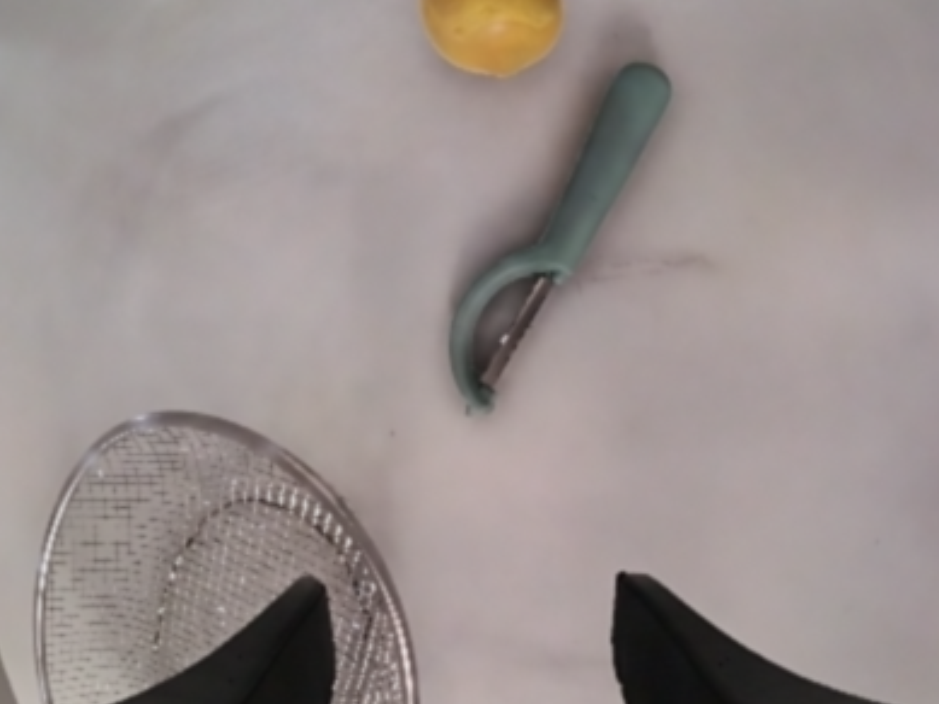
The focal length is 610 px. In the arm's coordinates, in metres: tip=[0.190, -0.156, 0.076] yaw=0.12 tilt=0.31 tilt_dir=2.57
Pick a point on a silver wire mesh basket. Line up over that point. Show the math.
Silver wire mesh basket: pixel (401, 640)
Where the gripper would land: (547, 484)
Gap right in the picture ≈ -0.043 m
Gap up in the picture ≈ -0.045 m
Picture right, in the arm's axes = (cos(yaw), sin(yaw)) = (cos(0.12), sin(0.12)) = (0.993, 0.120)
Picture up, in the arm's axes = (-sin(yaw), cos(yaw)) = (-0.120, 0.993)
Move = gap right · picture right + gap up · picture up = -0.043 · (0.993, 0.120) + (-0.045) · (-0.120, 0.993) = (-0.037, -0.050) m
Target = tip + move = (0.190, -0.156) + (-0.037, -0.050) = (0.153, -0.206) m
Length of the move = √((-0.037)² + (-0.050)²) = 0.062 m
Lined up already (within 0.02 m)? 0.062 ≥ 0.02, so no
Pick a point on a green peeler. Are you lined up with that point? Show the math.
Green peeler: pixel (614, 153)
Where the gripper would land: (547, 484)
Gap right in the picture ≈ 0.028 m
Gap up in the picture ≈ 0.134 m
Picture right, in the arm's axes = (cos(yaw), sin(yaw)) = (cos(0.12), sin(0.12)) = (0.993, 0.120)
Picture up, in the arm's axes = (-sin(yaw), cos(yaw)) = (-0.120, 0.993)
Move = gap right · picture right + gap up · picture up = 0.028 · (0.993, 0.120) + 0.134 · (-0.120, 0.993) = (0.012, 0.136) m
Target = tip + move = (0.190, -0.156) + (0.012, 0.136) = (0.202, -0.020) m
Length of the move = √(0.012² + 0.136²) = 0.137 m
Lined up (within 0.02 m)? 0.137 ≥ 0.02, so no
